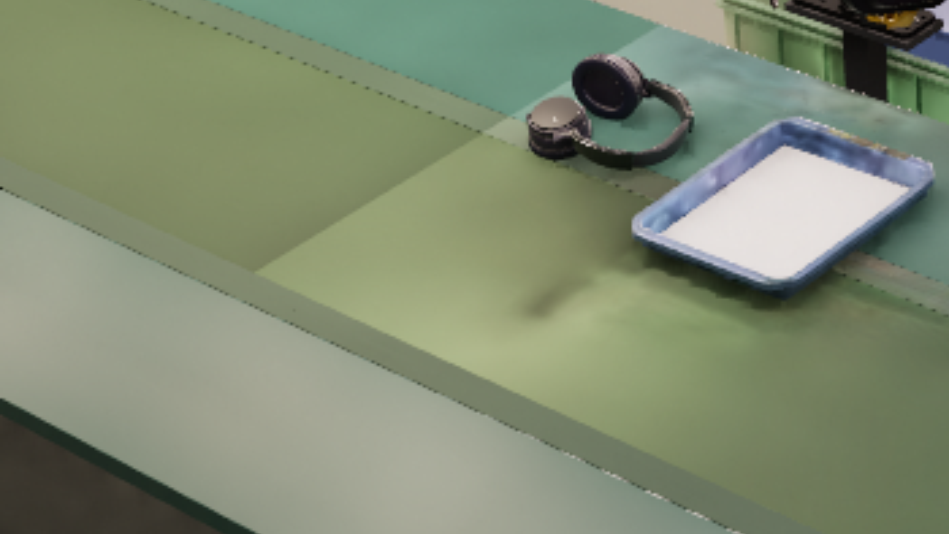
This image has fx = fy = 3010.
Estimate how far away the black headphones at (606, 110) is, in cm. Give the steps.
Real span ≈ 19.8 cm
Edge pixels: (542, 101), (693, 124)
Apparent span = √((693 - 542)² + (124 - 101)²) = 153 px
Depth = focal length · real span / apparent span = 3010 · 19.8 / 153 = 389.5 cm
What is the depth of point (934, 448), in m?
3.243
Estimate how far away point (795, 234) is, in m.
3.612
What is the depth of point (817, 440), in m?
3.271
